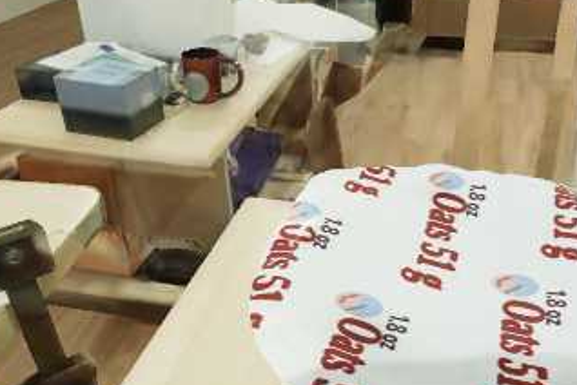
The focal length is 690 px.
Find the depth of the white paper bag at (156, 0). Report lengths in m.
~1.635 m
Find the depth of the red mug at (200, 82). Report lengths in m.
~1.408 m
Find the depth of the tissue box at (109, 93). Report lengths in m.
~1.240 m
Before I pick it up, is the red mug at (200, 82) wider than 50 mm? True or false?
true
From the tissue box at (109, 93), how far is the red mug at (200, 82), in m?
~0.220 m
